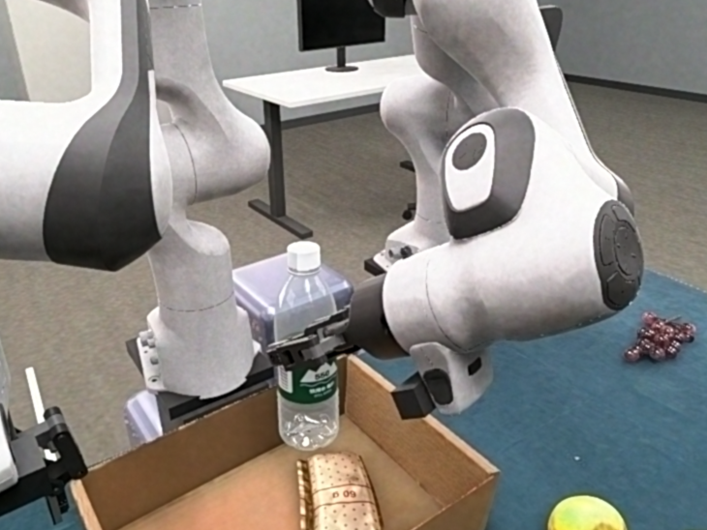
**Question:** Is the camera closer to the red grapes at x=662, y=331 than to pixel x=509, y=473?
**Answer:** no

**Question:** Is the camera closer to pixel x=611, y=335 than to pixel x=564, y=503?
**Answer:** no

**Question:** Is the camera closer to pixel x=420, y=173 than to the yellow fruit at x=571, y=525?
**Answer:** no

**Question:** Is the camera closer to pixel x=525, y=74 than to pixel x=434, y=416?
**Answer:** yes

**Question:** What's the depth to pixel x=417, y=274 (cm)? Roughly is fine.
**Answer:** ~46 centimeters

**Question:** Estimate the real-world distance between the yellow fruit at x=571, y=525 and the red grapes at x=662, y=331. I need it in cm. Roughly is fine.
**Answer:** ~49 centimeters

